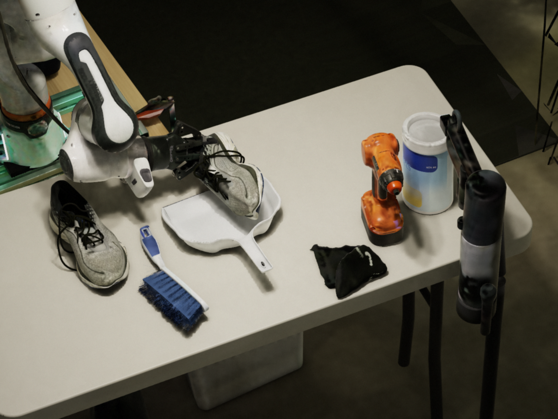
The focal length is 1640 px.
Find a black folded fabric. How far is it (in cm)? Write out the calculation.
Pixel: (360, 270)
Opposite edges: (335, 280), (378, 256)
Span in the image = √((378 − 335)² + (280 − 256)²) = 49 px
Real span ≈ 10.9 cm
Depth = focal length × real span / span in the image = 1640 × 10.9 / 49 = 364.8 cm
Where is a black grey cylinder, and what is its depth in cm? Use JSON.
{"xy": [477, 286], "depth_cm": 340.2}
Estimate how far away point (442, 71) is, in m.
5.164
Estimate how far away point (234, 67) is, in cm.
522.5
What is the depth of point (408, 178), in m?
3.533
